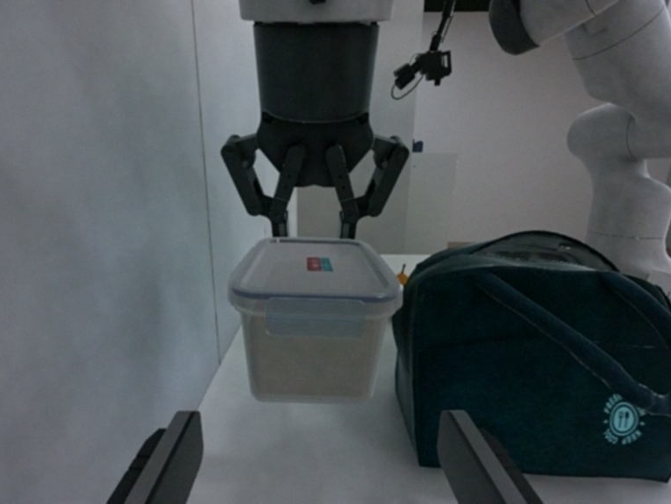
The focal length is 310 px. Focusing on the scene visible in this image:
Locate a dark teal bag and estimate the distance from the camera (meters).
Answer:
[605,400], 0.266 meters

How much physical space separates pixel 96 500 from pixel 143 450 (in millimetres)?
156

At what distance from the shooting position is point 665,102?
0.52 meters

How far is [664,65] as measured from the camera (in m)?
0.51

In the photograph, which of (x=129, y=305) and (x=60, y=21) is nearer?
(x=60, y=21)

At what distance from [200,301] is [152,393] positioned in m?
0.12

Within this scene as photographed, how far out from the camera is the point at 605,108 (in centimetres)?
63.3

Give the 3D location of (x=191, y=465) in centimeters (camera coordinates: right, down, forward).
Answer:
(-4.8, 7.0, 9.7)

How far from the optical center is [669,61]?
504 mm

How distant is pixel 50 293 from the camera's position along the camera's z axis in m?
0.14

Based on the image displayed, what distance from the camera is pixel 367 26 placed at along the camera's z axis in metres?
0.16

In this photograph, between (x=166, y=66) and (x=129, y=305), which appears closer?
(x=129, y=305)

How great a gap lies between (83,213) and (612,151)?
0.81 meters

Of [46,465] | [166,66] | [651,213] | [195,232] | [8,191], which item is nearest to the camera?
[8,191]

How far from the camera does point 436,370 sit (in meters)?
0.27

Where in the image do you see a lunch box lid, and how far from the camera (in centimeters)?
(321, 293), 14.2 centimeters

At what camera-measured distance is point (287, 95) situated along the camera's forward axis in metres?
0.17

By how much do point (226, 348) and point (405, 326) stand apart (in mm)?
292

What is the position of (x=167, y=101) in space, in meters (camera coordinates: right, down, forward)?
(-0.152, -0.134, 0.261)
